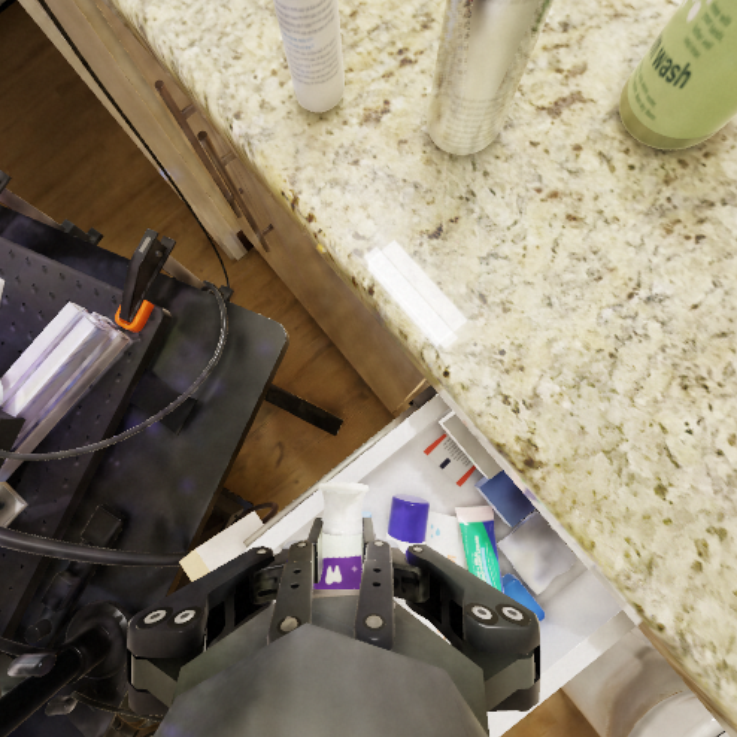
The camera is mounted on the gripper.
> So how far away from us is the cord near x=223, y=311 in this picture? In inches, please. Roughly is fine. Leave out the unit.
12
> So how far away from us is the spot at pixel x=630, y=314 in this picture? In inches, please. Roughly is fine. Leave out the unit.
8
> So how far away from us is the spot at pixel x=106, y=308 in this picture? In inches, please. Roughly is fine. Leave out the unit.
13
